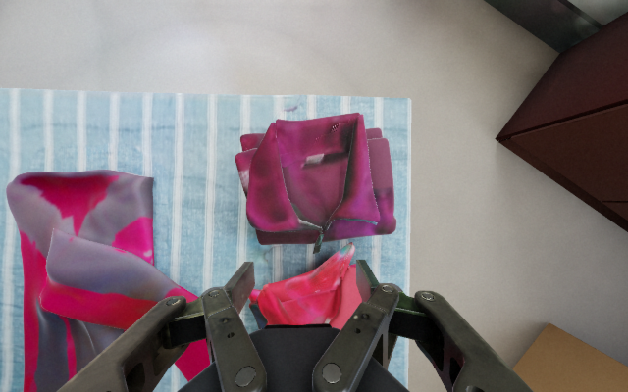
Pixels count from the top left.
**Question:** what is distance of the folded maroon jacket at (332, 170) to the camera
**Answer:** ~293 millimetres

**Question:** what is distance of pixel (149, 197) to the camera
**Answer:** ~406 millimetres

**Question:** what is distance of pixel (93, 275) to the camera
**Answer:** ~360 millimetres

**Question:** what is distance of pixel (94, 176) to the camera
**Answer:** ~383 millimetres

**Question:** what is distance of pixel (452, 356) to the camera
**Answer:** ~71 millimetres

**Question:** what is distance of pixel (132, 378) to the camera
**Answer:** ~74 millimetres

